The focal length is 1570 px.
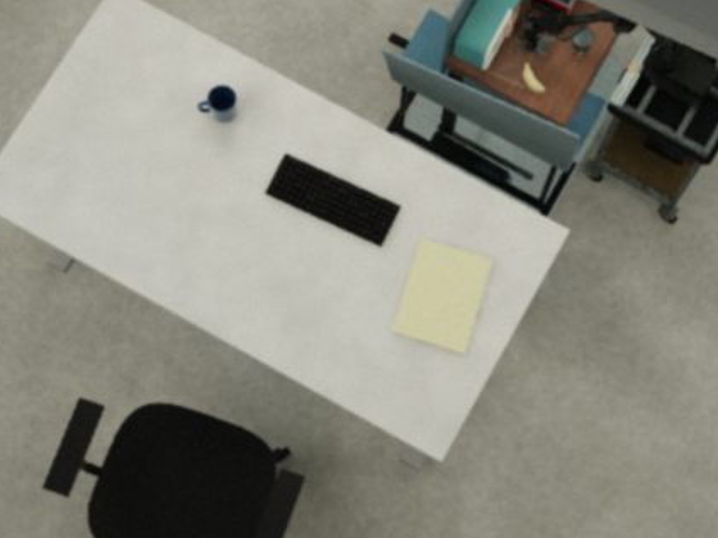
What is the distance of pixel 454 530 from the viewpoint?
4.889 m

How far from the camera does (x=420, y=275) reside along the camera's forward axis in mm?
4351

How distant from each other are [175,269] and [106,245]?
205 millimetres

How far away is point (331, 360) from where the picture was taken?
14.090 ft

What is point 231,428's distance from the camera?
176.63 inches

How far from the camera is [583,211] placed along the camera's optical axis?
516.5 cm

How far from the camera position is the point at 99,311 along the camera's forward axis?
506.9cm

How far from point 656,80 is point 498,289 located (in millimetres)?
801

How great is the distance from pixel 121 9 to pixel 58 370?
119.3 centimetres

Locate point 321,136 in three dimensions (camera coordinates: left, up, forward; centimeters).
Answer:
(10.6, 37.5, 446.5)

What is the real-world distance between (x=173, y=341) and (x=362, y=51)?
116.8cm

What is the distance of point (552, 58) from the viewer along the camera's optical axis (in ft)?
15.075

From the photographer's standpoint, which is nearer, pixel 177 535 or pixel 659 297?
pixel 177 535

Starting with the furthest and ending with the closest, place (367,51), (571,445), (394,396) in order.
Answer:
(367,51) > (571,445) > (394,396)

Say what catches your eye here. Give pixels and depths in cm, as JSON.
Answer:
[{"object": "mug", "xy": [221, 109], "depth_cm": 447.8}, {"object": "computer keyboard", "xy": [345, 212], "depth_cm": 438.4}]

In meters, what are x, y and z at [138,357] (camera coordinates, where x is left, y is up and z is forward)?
(0.701, -0.281, 5.030)

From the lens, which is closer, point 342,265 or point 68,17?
point 342,265

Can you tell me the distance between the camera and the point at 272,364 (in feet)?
14.079
